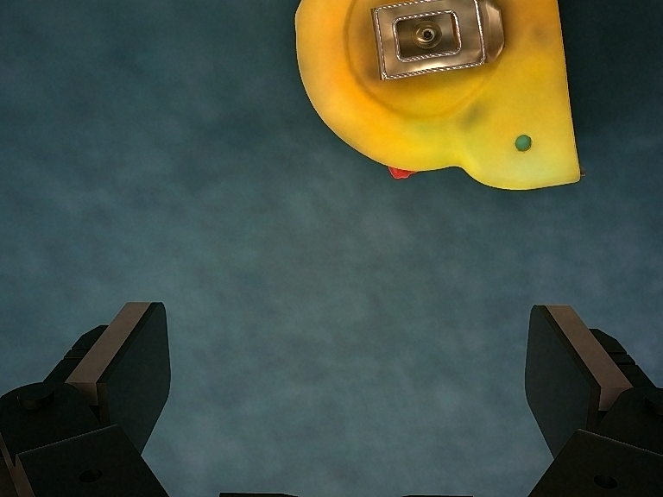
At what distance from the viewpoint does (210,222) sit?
22.8 centimetres

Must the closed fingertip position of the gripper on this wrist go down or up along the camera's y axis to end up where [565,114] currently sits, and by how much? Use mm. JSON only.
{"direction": "up", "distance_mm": 53}

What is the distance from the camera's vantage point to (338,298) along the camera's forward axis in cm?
23.5

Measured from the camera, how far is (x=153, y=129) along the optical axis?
0.220 metres

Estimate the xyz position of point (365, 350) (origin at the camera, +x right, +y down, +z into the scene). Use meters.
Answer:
(0.011, 0.034, 0.241)

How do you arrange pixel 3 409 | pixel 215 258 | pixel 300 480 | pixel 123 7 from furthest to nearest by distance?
1. pixel 300 480
2. pixel 215 258
3. pixel 123 7
4. pixel 3 409

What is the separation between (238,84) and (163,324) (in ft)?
0.304

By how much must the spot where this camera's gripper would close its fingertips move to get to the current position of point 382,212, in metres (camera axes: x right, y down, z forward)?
(0.013, -0.031, 0.072)

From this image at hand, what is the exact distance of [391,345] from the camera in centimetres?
24.0

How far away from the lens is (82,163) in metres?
0.224

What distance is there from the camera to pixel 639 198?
0.728 feet

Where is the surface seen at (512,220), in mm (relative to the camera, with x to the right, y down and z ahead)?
(56, -9, 225)

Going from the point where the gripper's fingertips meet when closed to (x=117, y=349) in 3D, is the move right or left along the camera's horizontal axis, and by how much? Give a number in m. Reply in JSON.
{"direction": "left", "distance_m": 0.040}

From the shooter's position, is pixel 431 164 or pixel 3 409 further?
pixel 431 164

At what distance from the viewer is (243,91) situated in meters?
0.215

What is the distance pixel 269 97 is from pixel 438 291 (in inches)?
3.19

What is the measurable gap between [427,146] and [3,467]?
0.401 ft

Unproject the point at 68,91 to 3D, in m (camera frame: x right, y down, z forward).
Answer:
(-0.079, -0.047, 0.217)

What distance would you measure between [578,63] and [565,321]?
0.104 metres

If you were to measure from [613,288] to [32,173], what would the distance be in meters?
0.187

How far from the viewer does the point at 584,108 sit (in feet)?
0.702

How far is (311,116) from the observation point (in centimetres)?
21.7

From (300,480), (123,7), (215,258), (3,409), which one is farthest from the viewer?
(300,480)

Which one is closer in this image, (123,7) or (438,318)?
(123,7)

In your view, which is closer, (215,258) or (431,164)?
(431,164)

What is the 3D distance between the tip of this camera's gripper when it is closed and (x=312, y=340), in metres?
0.088

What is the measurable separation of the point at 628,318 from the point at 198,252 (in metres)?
0.141
